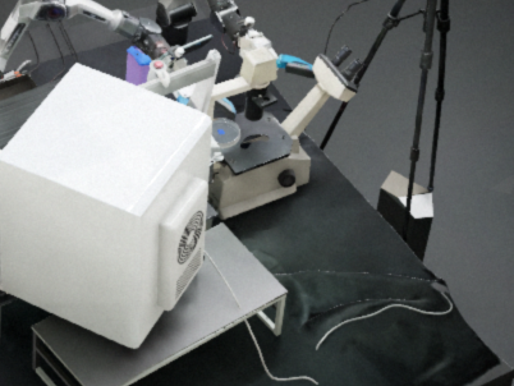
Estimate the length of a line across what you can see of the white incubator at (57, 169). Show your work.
Physical size ≈ 54.5 cm
Opposite edges: (9, 293), (97, 70)
Apparent size = sqrt((97 - 9)^2 + (293 - 70)^2) = 240 px
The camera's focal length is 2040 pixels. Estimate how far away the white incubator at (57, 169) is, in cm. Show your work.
Depth = focal length * physical size / apparent size = 2040 * 54.5 / 240 = 463.2 cm
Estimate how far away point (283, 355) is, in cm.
477.9
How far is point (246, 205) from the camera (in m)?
5.09
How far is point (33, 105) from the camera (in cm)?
508.6
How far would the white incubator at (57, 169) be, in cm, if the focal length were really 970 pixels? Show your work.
Depth = focal length * physical size / apparent size = 970 * 54.5 / 240 = 220.3 cm
